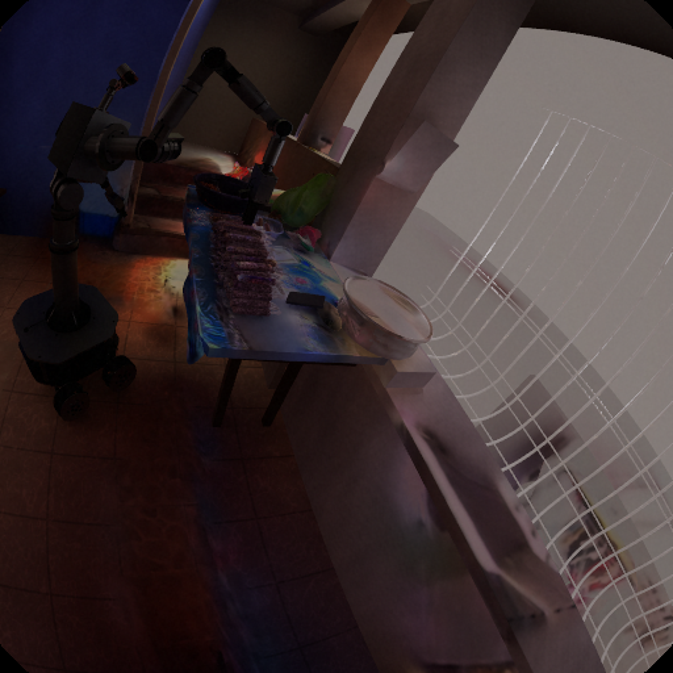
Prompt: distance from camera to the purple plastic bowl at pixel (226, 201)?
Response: It's roughly 120.8 cm from the lens.

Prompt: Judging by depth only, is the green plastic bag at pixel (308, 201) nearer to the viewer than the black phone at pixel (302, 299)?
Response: no

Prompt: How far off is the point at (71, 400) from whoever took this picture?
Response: It's about 100.6 cm away.

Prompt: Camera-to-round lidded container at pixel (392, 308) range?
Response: 95.3 cm from the camera.

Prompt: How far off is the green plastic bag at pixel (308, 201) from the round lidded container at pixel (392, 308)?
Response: Around 72.9 cm.

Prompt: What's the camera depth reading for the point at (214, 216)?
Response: Estimated at 112.4 cm.

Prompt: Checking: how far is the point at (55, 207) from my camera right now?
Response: Maybe 78.1 cm.

